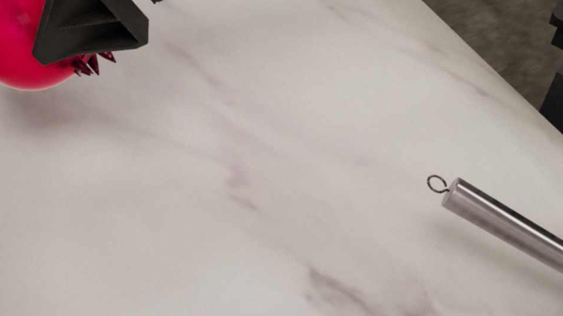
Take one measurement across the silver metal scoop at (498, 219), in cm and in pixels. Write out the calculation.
Real span ≈ 1.9 cm
Opposite edges: (490, 234), (506, 206)
Apparent span = √((506 − 490)² + (234 − 206)²) = 32 px
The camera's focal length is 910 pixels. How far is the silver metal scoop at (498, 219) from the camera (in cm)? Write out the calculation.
Distance from the camera = focal length × real span / apparent span = 910 × 1.9 / 32 = 54.0 cm
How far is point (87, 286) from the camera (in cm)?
59.0
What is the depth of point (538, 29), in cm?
181.0
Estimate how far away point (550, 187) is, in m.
0.651
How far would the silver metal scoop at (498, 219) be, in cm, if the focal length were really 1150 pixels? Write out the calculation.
Distance from the camera = focal length × real span / apparent span = 1150 × 1.9 / 32 = 68.3 cm
